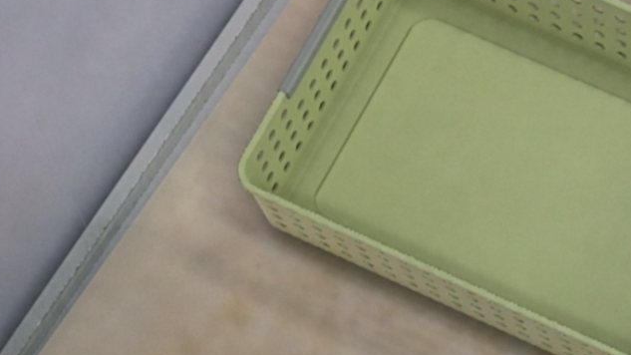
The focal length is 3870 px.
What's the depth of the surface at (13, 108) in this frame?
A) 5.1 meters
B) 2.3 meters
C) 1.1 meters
B
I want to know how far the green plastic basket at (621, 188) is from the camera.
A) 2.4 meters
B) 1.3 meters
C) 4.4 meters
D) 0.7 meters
A
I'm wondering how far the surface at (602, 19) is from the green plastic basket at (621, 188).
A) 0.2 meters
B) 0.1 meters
B
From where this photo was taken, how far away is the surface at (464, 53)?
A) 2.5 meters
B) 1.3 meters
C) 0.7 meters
A
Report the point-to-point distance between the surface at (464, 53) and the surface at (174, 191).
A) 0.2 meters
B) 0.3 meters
A
